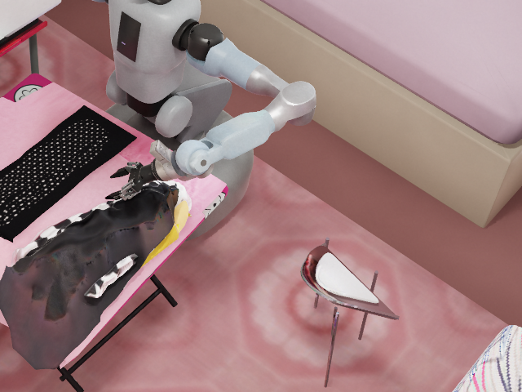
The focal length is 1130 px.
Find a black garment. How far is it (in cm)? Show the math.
Position in the image: (52, 285)
Endpoints: (11, 337), (160, 183)
Span in pixels = √((160 − 11)² + (337 − 183)²) = 214 px
Physical span ≈ 63.7 cm
Depth = focal length × physical span / span in pixels = 1130 × 63.7 / 214 = 336.4 cm
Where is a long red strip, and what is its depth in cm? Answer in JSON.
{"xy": [6, 46], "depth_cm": 360.1}
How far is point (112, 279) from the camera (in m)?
3.170
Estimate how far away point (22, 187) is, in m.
3.420
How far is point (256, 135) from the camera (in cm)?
311.5
